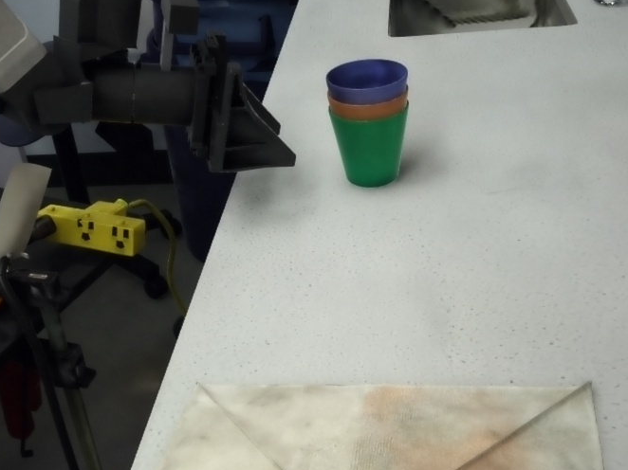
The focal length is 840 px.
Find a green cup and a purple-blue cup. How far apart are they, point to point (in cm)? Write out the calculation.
Green cup: at (371, 153), depth ≈ 81.0 cm
Purple-blue cup: at (372, 81), depth ≈ 84.3 cm
Difference in the image plane ≈ 7.5 cm
Depth difference = 84.3 - 81.0 = 3.3 cm
Straight-line distance = sqrt(difference in the image plane^2 + depth difference^2) = sqrt(7.5^2 + 3.3^2) = 8.2 cm
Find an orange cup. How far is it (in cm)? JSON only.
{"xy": [397, 102], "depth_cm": 78.7}
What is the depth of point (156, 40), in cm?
206.1
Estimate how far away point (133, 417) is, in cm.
184.6
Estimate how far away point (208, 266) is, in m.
0.76
